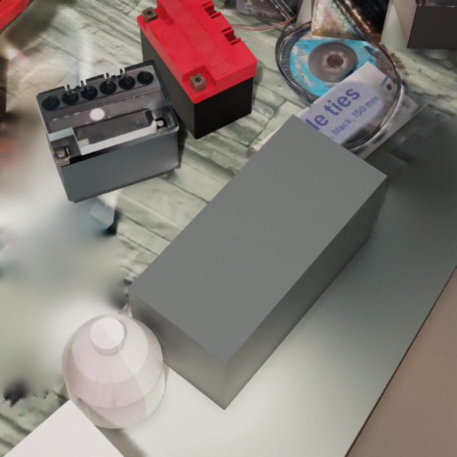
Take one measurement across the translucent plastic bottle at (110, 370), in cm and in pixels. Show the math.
Physical span ≈ 7.9 cm
Opposite edges: (64, 380), (162, 361)
Apparent span = √((162 − 64)² + (380 − 361)²) = 100 px
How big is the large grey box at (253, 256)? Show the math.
Physical span ≈ 23.8 cm
Opposite edges: (164, 363), (344, 148)
Apparent span = √((344 − 164)² + (363 − 148)²) = 280 px
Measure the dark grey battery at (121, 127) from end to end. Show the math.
Physical span ≈ 11.5 cm
Opposite edges: (50, 150), (173, 111)
Apparent span = √((173 − 50)² + (150 − 111)²) = 129 px
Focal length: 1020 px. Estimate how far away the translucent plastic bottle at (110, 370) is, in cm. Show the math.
Distance from the camera = focal length × physical span ÷ apparent span = 1020 × 7.9 ÷ 100 = 80.6 cm
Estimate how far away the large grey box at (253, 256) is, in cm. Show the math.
Distance from the camera = focal length × physical span ÷ apparent span = 1020 × 23.8 ÷ 280 = 86.7 cm
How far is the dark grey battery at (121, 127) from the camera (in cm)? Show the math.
Distance from the camera = focal length × physical span ÷ apparent span = 1020 × 11.5 ÷ 129 = 90.9 cm
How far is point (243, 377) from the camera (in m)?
0.853
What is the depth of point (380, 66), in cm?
104.1
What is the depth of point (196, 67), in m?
0.939
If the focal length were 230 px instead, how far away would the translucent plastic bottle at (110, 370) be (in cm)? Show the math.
Distance from the camera = focal length × physical span ÷ apparent span = 230 × 7.9 ÷ 100 = 18.2 cm
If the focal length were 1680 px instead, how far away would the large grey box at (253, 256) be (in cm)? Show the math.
Distance from the camera = focal length × physical span ÷ apparent span = 1680 × 23.8 ÷ 280 = 142.8 cm
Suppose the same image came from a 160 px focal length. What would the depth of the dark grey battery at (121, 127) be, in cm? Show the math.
Distance from the camera = focal length × physical span ÷ apparent span = 160 × 11.5 ÷ 129 = 14.3 cm
